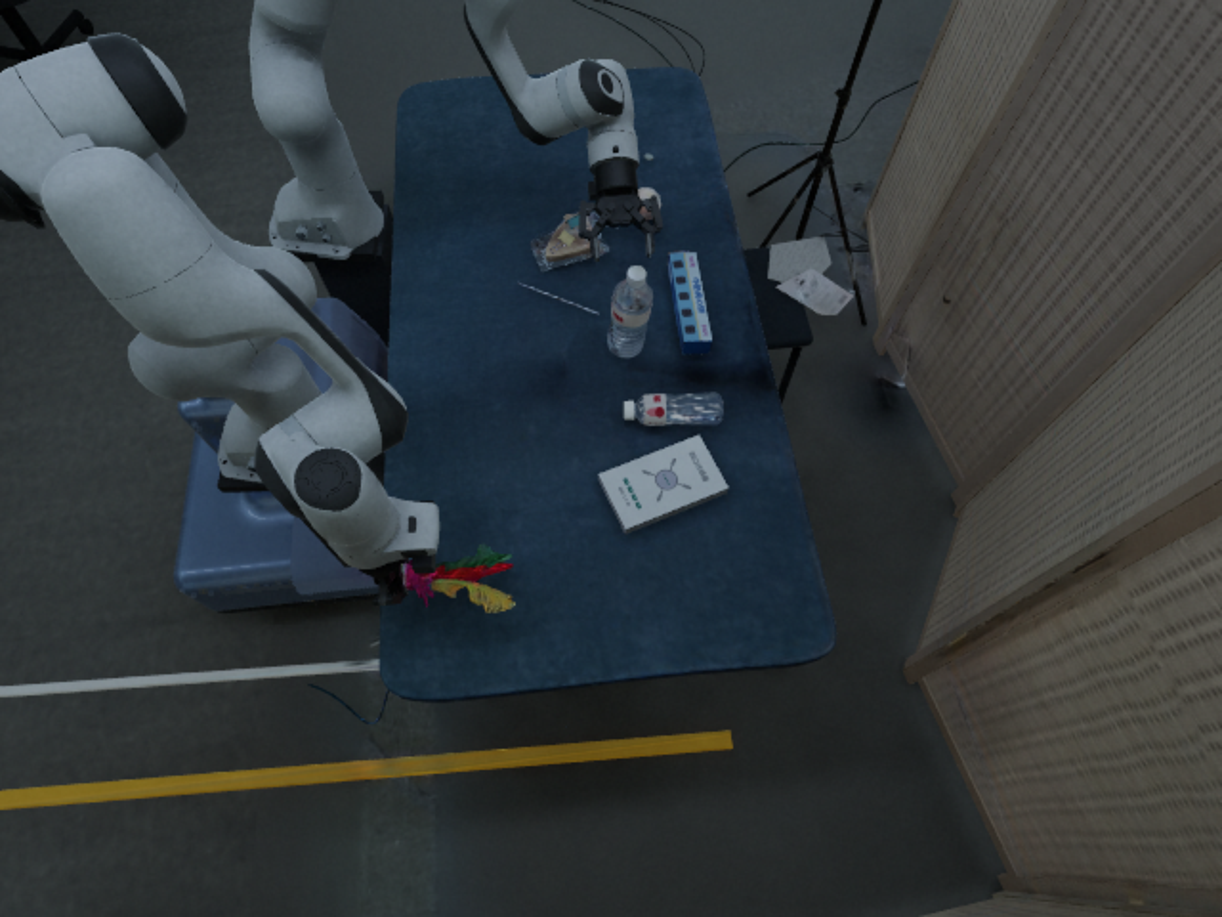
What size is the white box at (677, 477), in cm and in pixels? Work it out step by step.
Physical size ≈ 19.4 cm
Edge pixels: (611, 504), (715, 462)
Size in the image = √((715 − 611)² + (504 − 462)²) = 112 px
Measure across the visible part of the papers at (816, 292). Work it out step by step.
Physical size ≈ 14.2 cm
Edge pixels: (792, 277), (841, 309)
Size in the image = √((841 − 792)² + (309 − 277)²) = 59 px
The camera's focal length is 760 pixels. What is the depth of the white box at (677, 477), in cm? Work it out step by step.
Distance from the camera = focal length × physical size / size in the image = 760 × 19.4 / 112 = 131.6 cm
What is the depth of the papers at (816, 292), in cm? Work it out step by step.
Distance from the camera = focal length × physical size / size in the image = 760 × 14.2 / 59 = 182.9 cm
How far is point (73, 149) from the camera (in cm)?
66.7
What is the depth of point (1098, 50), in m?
1.344
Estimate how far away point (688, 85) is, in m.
1.759
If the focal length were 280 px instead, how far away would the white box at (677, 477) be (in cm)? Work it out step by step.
Distance from the camera = focal length × physical size / size in the image = 280 × 19.4 / 112 = 48.5 cm
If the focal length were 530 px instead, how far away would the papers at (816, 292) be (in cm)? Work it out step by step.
Distance from the camera = focal length × physical size / size in the image = 530 × 14.2 / 59 = 127.6 cm
